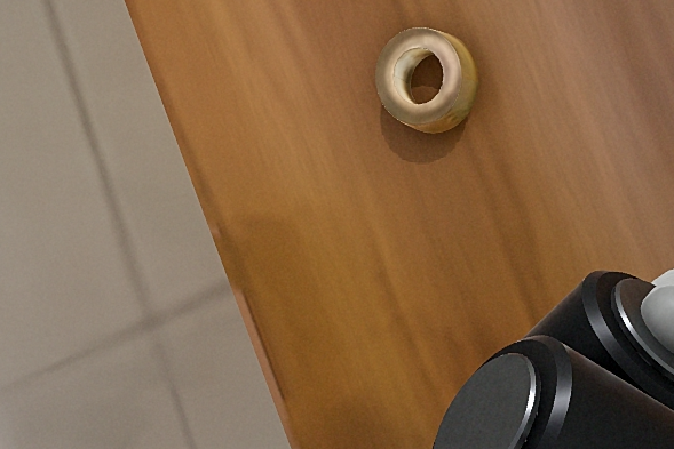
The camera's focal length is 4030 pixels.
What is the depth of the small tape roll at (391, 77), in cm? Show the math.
Real span ≈ 4.7 cm
Opposite edges: (376, 63), (475, 96)
Span in the image = √((475 - 376)² + (96 - 63)²) = 104 px
Depth = focal length · real span / span in the image = 4030 · 4.7 / 104 = 182.1 cm
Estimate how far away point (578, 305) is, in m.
1.218
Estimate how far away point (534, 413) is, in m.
1.153
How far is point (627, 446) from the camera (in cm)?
115.7
